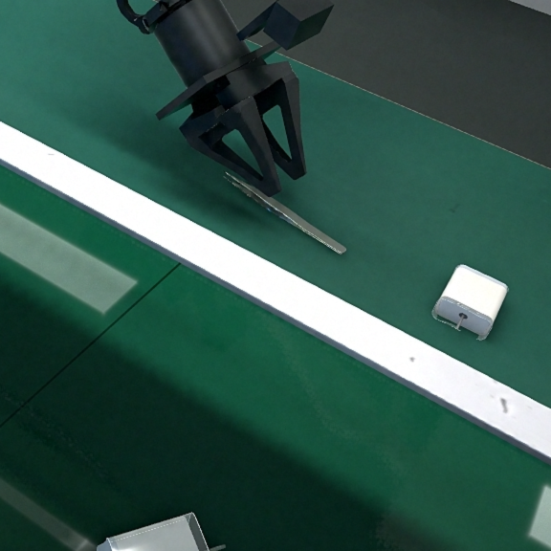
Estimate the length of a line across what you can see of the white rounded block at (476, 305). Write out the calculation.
Physical span ≈ 4.0 cm
Edges: (444, 289), (497, 315)
Span in pixels = √((497 − 444)² + (315 − 289)²) = 59 px
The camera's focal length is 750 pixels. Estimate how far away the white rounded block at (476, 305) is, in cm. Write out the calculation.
Distance from the camera = focal length × physical span ÷ span in pixels = 750 × 4.0 ÷ 59 = 50.8 cm
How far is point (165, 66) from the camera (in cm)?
75.7
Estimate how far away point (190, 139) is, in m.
0.581
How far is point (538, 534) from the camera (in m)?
0.437
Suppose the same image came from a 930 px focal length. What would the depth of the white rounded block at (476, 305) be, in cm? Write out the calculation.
Distance from the camera = focal length × physical span ÷ span in pixels = 930 × 4.0 ÷ 59 = 63.1 cm
